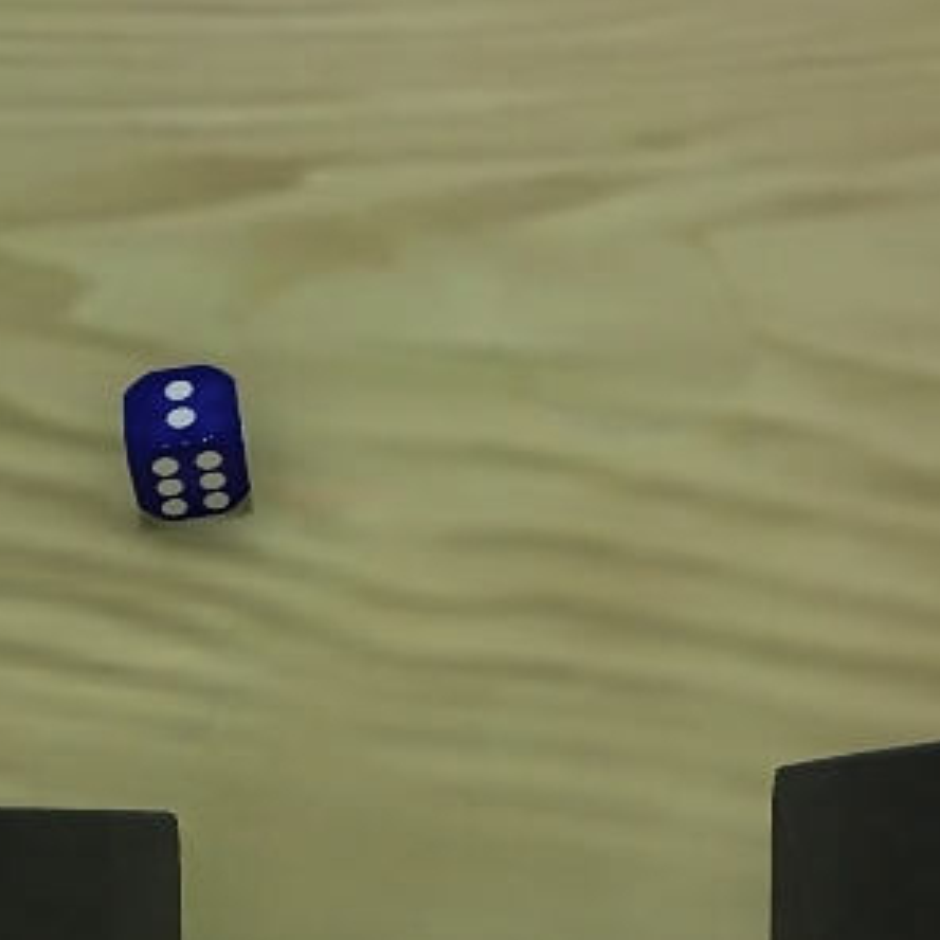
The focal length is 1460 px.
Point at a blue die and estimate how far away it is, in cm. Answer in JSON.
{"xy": [179, 443], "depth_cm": 15.0}
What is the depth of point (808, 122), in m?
0.212
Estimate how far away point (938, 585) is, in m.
0.152
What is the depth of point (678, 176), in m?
0.203
